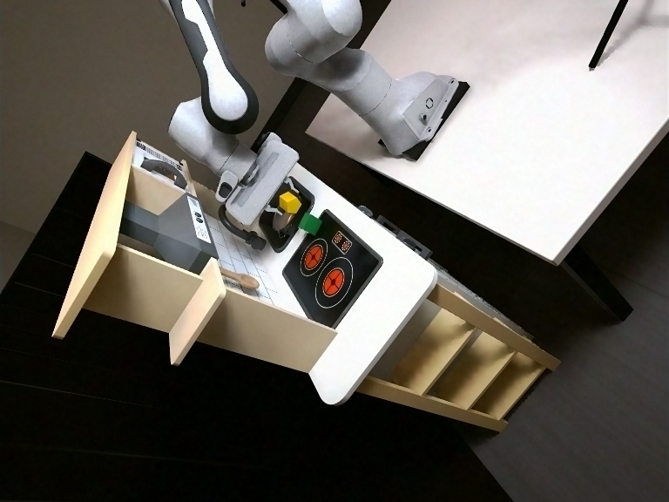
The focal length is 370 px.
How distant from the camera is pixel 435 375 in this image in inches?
27.87

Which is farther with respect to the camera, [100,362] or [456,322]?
[100,362]

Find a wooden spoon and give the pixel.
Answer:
(250, 281)

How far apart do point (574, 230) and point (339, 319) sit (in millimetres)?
402

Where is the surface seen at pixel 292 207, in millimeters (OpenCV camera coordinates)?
(-96, -98, 851)

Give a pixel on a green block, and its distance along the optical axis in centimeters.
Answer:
[310,220], 84.8 centimeters

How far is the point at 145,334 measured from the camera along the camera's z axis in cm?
168.0

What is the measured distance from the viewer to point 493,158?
72.8cm

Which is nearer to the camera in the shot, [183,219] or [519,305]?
[183,219]

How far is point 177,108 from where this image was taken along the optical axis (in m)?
0.729

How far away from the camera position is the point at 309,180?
3.309 feet

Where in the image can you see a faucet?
(231,228)

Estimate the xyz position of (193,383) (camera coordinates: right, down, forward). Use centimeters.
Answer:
(-60.9, 57.2, 162.2)

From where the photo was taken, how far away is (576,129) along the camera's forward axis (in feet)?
2.048

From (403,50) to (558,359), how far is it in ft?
3.197

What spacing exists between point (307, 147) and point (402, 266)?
2004mm

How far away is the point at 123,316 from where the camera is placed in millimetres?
500

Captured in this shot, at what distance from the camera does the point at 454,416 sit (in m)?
0.798

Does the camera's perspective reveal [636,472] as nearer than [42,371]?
Yes

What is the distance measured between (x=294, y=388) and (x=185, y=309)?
3.738ft
